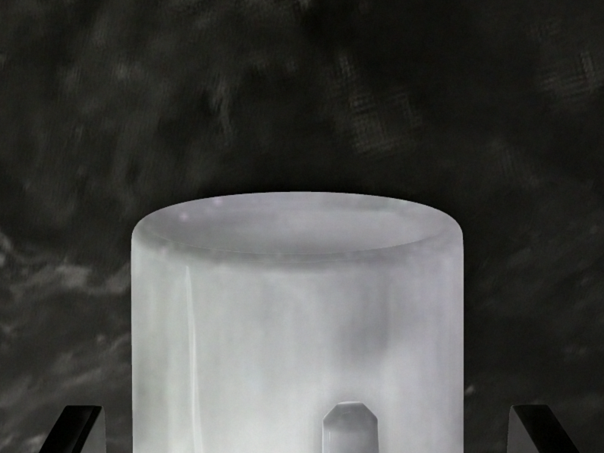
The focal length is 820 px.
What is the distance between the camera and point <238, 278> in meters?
Around 0.133 m.
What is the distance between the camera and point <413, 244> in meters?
Around 0.140 m.
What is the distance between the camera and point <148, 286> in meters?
Around 0.145 m.
